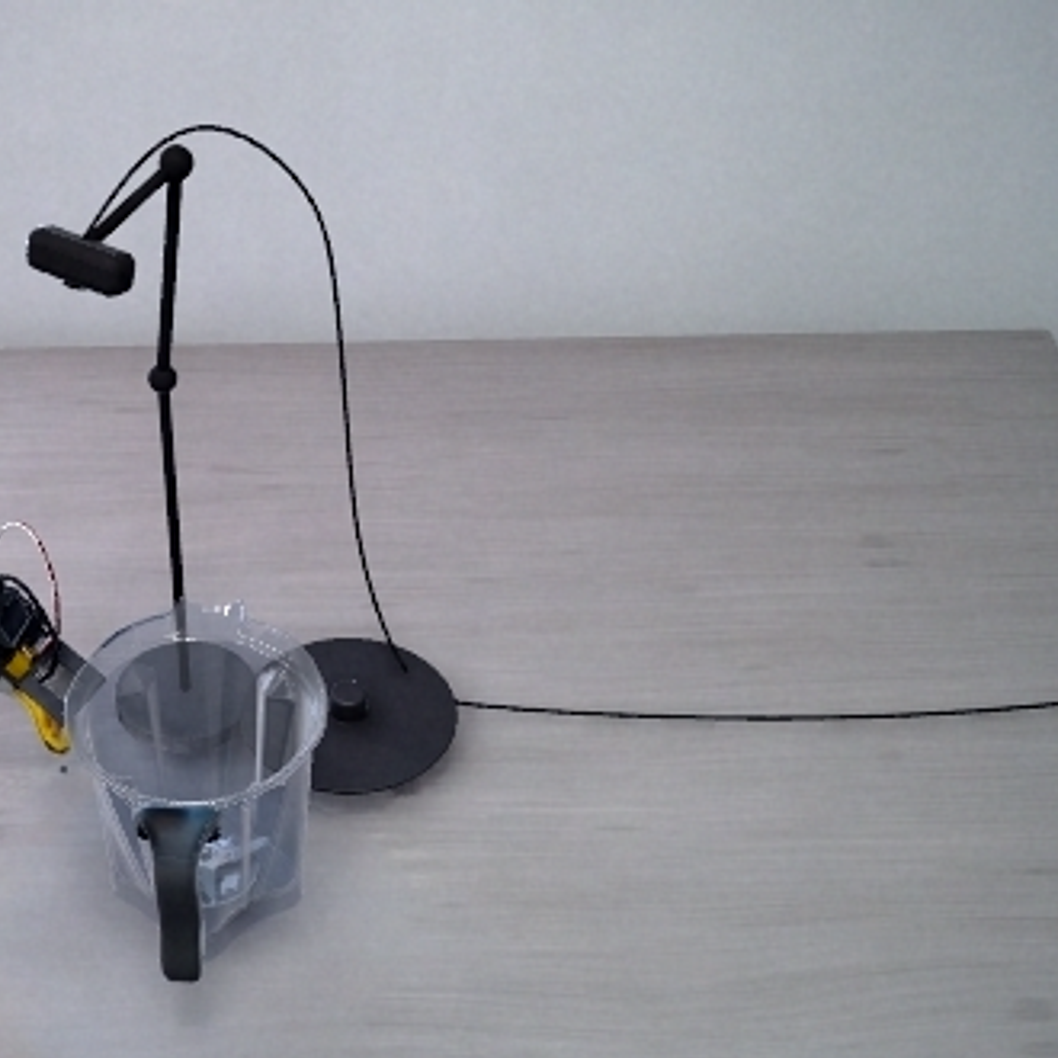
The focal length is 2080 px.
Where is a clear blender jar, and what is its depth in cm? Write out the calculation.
Pixel: (184, 700)
Edge pixels: (166, 613), (259, 922)
Apparent size = sqrt((259 - 166)^2 + (922 - 613)^2) = 323 px
Actual size ≈ 24.0 cm
Depth = focal length * actual size / apparent size = 2080 * 24.0 / 323 = 154.6 cm
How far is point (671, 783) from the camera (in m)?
1.643
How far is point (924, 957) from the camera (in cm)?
151.2
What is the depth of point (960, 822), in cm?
160.9
